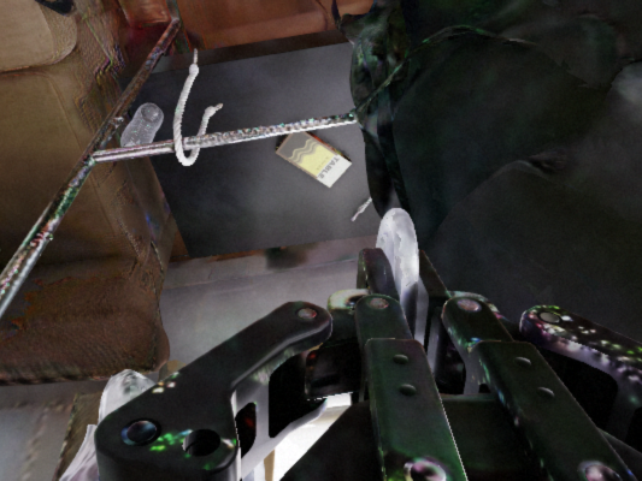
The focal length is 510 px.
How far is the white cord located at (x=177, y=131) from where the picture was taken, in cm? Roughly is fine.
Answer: Close to 82 centimetres.
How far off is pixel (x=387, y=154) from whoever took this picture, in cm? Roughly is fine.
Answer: Close to 73 centimetres.
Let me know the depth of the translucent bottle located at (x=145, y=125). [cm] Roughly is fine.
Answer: 113 centimetres or so.
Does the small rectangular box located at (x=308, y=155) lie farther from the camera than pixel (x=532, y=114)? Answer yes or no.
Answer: Yes
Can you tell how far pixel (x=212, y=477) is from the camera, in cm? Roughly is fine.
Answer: That's 8 centimetres.
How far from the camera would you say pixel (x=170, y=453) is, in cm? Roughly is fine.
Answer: It's 8 centimetres away.
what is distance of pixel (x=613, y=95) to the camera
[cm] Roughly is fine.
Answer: 39 centimetres or so.
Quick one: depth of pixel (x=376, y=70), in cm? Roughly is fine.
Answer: The depth is 82 centimetres.
